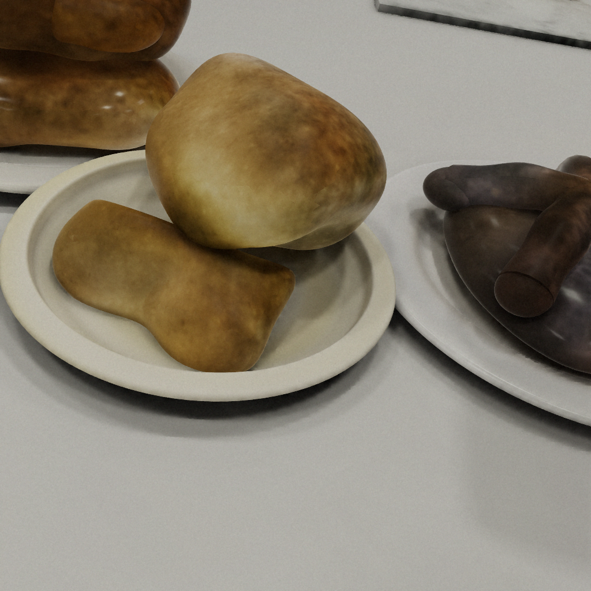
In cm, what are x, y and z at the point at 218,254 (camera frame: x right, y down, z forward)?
(-2.6, -1.4, 22.3)

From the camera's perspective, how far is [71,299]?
23.5 cm

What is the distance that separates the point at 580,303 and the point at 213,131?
147 mm

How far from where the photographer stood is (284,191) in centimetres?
20.1

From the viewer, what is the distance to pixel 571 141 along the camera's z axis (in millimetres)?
436

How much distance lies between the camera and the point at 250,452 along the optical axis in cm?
20.3

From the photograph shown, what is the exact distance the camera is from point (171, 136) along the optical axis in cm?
22.3

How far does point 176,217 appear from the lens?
218mm

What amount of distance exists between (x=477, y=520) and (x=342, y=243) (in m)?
0.128

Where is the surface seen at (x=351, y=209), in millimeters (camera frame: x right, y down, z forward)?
(19, -29, 226)

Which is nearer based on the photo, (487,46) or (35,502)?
(35,502)

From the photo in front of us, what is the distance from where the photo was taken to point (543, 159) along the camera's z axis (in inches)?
16.00

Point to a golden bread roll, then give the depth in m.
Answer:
(240,122), 0.213 m

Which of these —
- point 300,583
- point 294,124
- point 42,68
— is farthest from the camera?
point 42,68

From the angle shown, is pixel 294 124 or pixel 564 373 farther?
pixel 564 373

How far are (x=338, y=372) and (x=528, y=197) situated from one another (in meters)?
0.124

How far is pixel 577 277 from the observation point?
0.832 ft

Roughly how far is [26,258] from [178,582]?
122 millimetres
